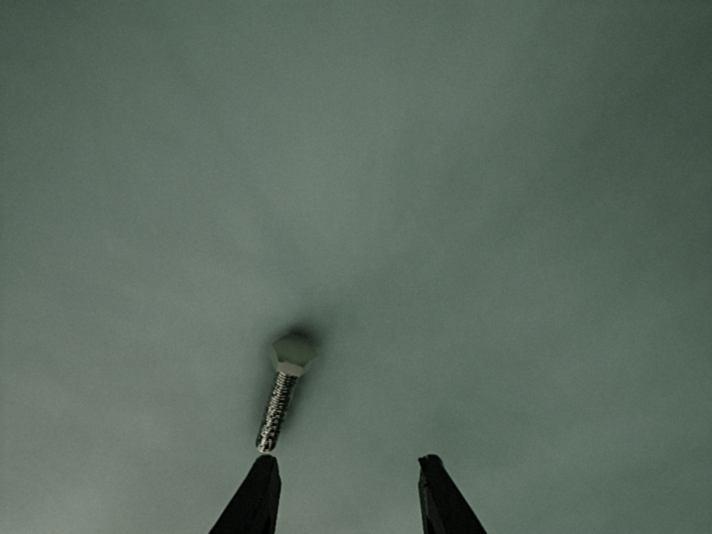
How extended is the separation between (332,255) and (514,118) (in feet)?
0.25

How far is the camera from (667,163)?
118 millimetres

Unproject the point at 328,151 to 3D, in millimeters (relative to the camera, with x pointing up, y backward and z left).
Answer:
(38, -116, 9)

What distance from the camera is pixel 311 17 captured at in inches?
3.96

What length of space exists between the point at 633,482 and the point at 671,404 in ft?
0.18

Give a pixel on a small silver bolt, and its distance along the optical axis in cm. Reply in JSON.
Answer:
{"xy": [292, 353], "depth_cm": 13.6}

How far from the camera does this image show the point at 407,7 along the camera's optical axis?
100mm

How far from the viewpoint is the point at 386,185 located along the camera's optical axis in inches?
4.75

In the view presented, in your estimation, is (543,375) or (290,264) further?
(543,375)

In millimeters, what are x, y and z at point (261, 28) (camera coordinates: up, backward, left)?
(68, -102, 27)

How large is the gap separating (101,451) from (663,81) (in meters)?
0.27

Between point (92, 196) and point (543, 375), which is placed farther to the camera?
point (543, 375)

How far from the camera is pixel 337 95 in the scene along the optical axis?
0.11m

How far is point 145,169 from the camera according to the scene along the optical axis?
0.387 feet

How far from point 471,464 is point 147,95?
20.9cm

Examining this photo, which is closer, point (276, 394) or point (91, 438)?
point (276, 394)

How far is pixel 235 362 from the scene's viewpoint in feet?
0.50

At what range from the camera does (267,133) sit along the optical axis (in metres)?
0.11
